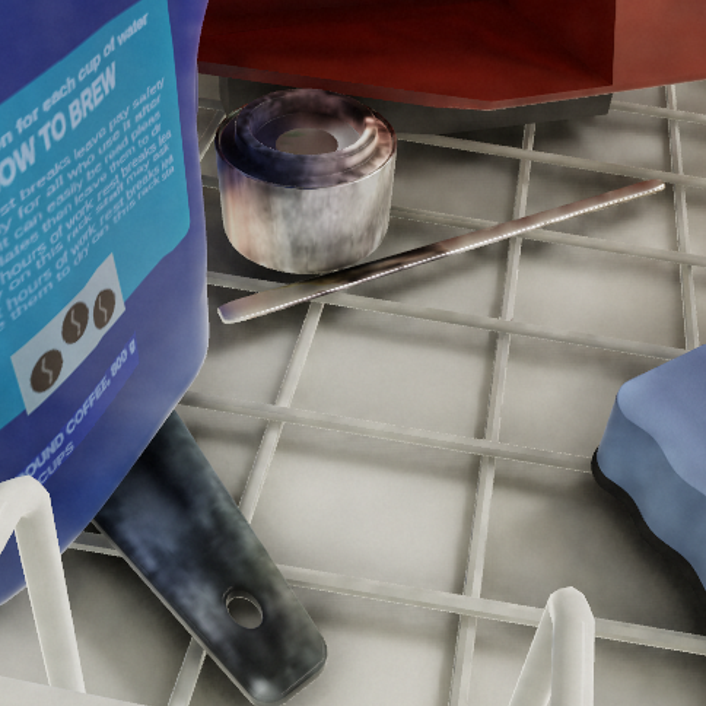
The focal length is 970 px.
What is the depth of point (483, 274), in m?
0.25
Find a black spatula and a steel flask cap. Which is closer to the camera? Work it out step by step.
Black spatula: pixel (171, 541), depth ≈ 16.9 cm
Steel flask cap: pixel (305, 218), depth ≈ 21.5 cm
Depths: 16.9 < 21.5
Answer: black spatula
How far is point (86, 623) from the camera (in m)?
0.17
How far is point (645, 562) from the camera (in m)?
0.19
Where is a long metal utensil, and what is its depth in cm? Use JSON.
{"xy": [490, 234], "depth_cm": 24.6}
